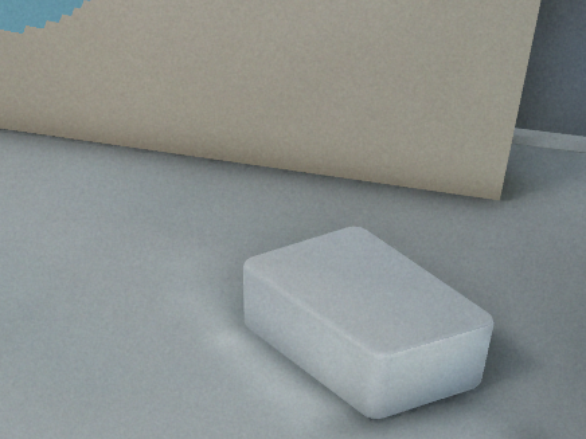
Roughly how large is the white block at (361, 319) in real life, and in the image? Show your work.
True span ≈ 4.3 cm
Edges: (264, 253), (465, 390)
Span in the image = sqrt((465 - 264)^2 + (390 - 253)^2) = 243 px
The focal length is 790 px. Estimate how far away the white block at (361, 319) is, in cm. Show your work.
Distance from the camera = focal length * true span / span in the image = 790 * 4.3 / 243 = 14.0 cm
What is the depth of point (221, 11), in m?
0.185
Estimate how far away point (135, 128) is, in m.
0.209
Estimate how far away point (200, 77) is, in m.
0.196
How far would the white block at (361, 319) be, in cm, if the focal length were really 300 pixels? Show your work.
Distance from the camera = focal length * true span / span in the image = 300 * 4.3 / 243 = 5.3 cm
